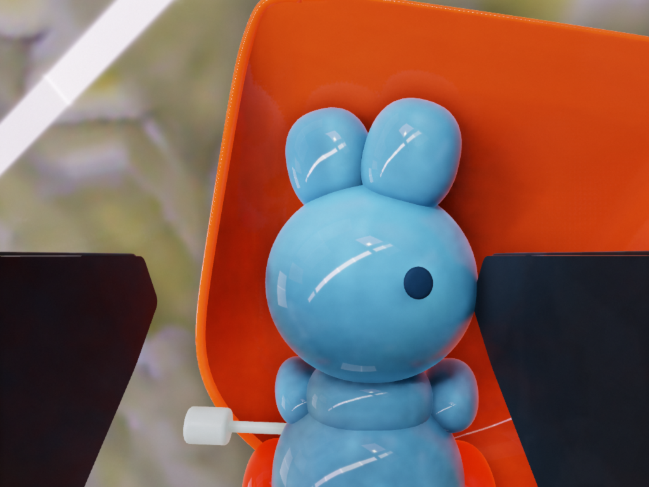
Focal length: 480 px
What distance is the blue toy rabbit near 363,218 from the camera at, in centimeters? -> 7.9 cm
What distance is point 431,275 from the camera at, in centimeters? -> 7.6 cm
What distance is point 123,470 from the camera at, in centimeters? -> 15.4 cm
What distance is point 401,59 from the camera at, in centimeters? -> 9.1 cm
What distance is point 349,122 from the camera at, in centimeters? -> 9.0 cm
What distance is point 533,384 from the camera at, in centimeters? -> 6.4 cm
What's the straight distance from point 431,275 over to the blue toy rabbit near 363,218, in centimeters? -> 1.4 cm
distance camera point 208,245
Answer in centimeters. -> 10.6 cm
